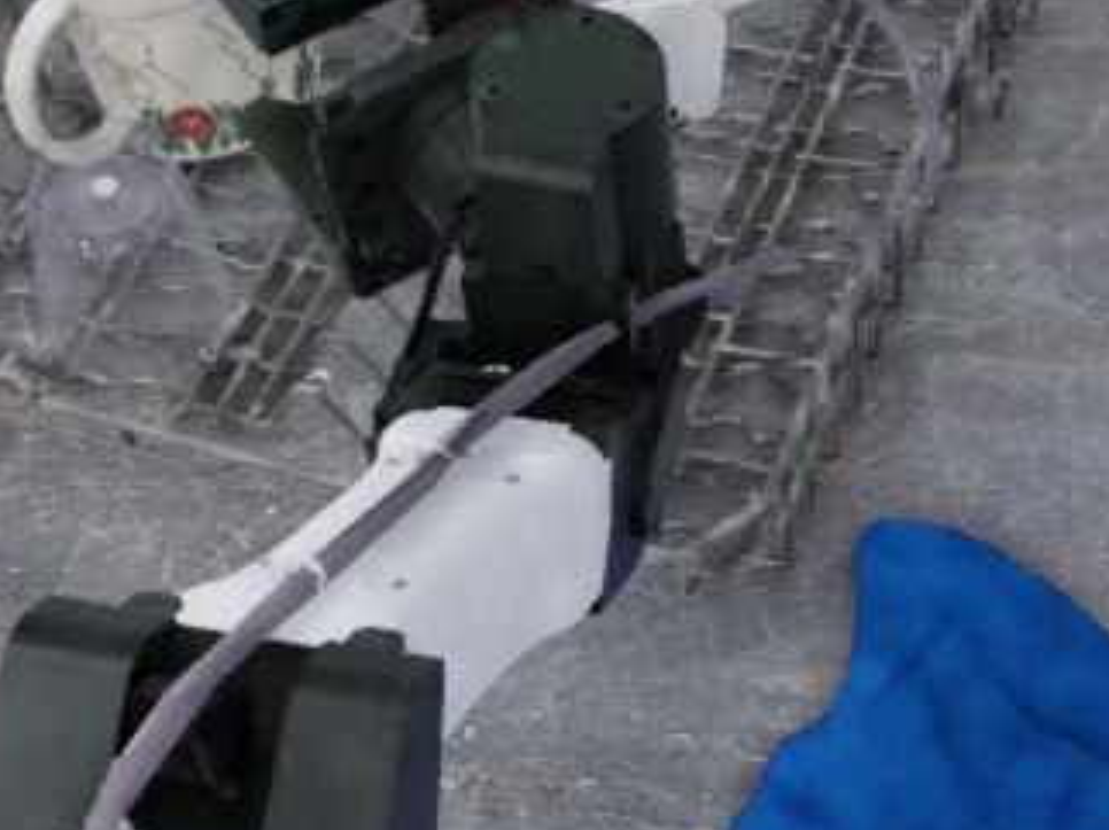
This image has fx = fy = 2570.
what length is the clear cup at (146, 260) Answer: Taking its longest dimension, the clear cup at (146, 260) measures about 111 mm.
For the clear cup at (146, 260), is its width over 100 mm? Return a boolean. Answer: false
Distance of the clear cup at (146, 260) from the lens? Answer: The clear cup at (146, 260) has a depth from the camera of 1088 mm.
